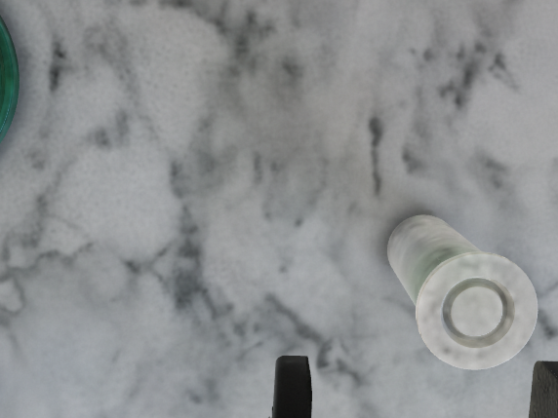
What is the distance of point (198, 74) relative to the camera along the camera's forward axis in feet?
0.92

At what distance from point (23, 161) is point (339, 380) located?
0.509 feet

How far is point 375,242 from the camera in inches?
11.40

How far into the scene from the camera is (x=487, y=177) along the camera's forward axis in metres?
0.28

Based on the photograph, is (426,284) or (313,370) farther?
(313,370)

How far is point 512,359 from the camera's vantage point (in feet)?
0.97

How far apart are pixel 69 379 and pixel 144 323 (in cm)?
4.0

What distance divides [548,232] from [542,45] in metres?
0.07

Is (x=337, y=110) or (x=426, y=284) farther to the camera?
(x=337, y=110)

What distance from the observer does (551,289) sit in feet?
0.96

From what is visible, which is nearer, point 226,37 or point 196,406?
point 226,37

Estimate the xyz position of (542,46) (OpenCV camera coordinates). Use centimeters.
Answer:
(10.2, -6.3, 27.7)

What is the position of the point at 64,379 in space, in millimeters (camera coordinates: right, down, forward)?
(-89, 71, 300)

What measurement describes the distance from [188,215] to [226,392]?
0.08m

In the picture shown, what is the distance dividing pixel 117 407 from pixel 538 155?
0.20 meters

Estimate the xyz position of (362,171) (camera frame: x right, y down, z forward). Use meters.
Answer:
(0.033, -0.015, 0.285)

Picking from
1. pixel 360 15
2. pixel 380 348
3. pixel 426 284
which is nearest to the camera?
pixel 426 284

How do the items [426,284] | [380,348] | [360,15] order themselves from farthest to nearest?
[380,348]
[360,15]
[426,284]

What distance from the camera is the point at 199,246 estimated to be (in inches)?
11.44

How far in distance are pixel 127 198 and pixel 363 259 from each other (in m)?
0.10

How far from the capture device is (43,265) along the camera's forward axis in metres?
0.29

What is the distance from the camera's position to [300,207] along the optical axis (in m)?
0.29

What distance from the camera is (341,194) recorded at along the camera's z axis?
287mm
